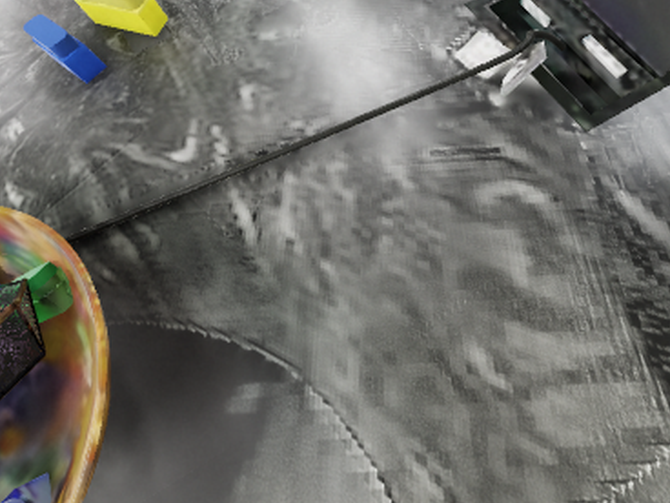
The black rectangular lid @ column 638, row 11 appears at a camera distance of 0.398 m.
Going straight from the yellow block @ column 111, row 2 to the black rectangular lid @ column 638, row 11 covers 0.606 m.
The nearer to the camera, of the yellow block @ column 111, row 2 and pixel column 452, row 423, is pixel column 452, row 423.
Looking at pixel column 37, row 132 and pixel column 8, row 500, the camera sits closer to pixel column 8, row 500.
